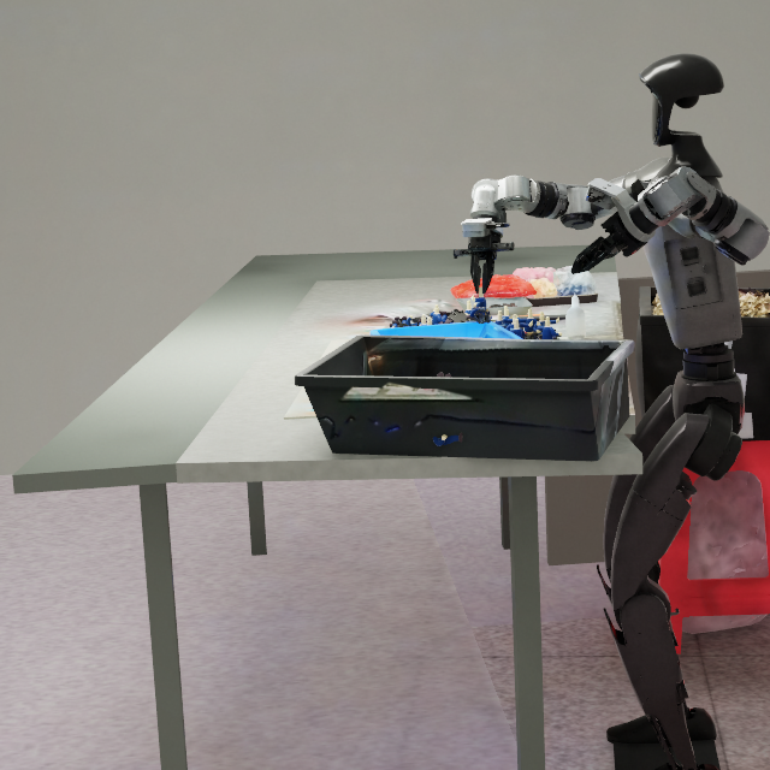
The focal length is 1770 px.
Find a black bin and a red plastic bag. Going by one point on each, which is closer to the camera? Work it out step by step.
Black bin: at (561, 375), depth: about 275.1 cm
Red plastic bag: at (496, 286), depth: about 373.0 cm
Depths: 275.1 < 373.0
Closer to the camera: black bin
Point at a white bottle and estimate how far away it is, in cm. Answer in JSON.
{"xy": [575, 323], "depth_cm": 332.3}
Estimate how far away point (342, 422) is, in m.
2.549
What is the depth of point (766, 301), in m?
3.727
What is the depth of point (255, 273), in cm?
440.5
